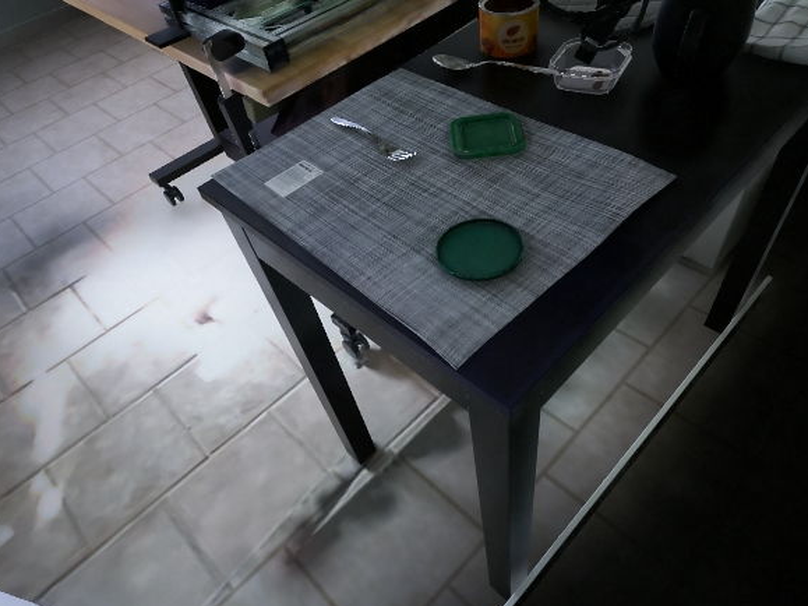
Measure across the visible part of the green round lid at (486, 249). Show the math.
True size ~ 8.8 cm
Edges: (435, 249), (524, 249)
Apparent size = 524 - 435 = 89 px
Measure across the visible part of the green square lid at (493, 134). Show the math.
True size ~ 8.7 cm
Edges: (450, 140), (523, 131)
Apparent size = sqrt((523 - 450)**2 + (140 - 131)**2) = 74 px
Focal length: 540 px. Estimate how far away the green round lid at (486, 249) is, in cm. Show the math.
Distance = focal length * true size / apparent size = 540 * 8.8 / 89 = 53.4 cm
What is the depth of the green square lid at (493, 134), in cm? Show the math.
Distance = focal length * true size / apparent size = 540 * 8.7 / 74 = 63.5 cm
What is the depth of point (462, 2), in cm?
107.1
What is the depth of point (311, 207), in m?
0.617
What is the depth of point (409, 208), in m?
0.592
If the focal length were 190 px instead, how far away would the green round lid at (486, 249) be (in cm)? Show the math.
Distance = focal length * true size / apparent size = 190 * 8.8 / 89 = 18.8 cm
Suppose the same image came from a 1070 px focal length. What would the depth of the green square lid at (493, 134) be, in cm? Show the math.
Distance = focal length * true size / apparent size = 1070 * 8.7 / 74 = 125.8 cm
